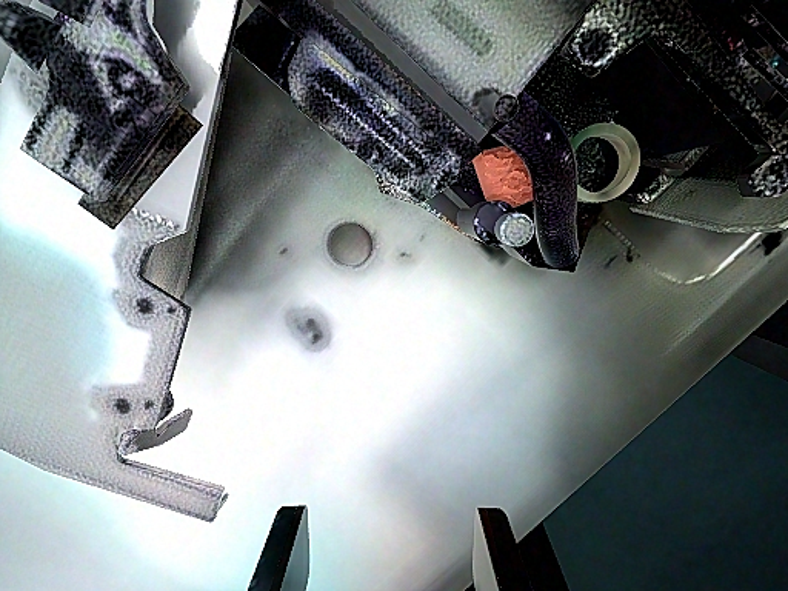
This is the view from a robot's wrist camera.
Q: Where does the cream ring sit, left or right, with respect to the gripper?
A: right
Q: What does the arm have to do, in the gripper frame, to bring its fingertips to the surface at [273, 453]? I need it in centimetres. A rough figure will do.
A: 9 cm to the left / 9 cm down / 16 cm forward
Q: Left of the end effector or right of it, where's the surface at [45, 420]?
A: left
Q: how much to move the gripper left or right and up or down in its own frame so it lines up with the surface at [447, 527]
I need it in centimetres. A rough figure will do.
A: 4 cm to the right / 15 cm down
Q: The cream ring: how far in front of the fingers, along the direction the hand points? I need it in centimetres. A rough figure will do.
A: ~9 cm
